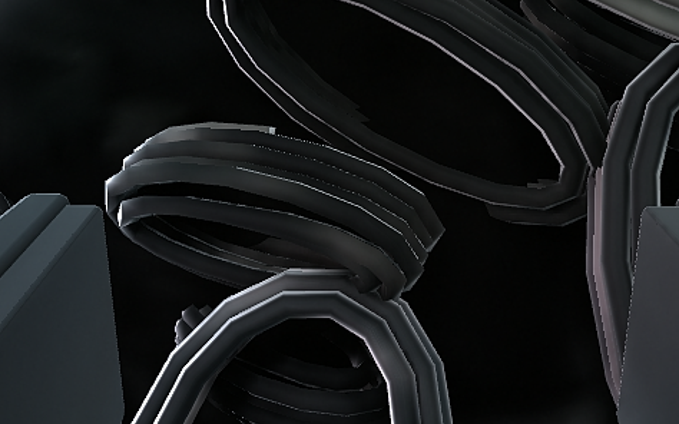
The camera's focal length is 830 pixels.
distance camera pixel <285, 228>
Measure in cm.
11.0 cm.
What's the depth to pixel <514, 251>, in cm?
12.8 cm.
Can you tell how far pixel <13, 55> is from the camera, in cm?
15.1 cm.
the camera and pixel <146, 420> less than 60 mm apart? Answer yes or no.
No.
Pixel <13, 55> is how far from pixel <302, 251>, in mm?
69 mm.
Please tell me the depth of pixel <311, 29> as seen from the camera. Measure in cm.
14.7 cm.
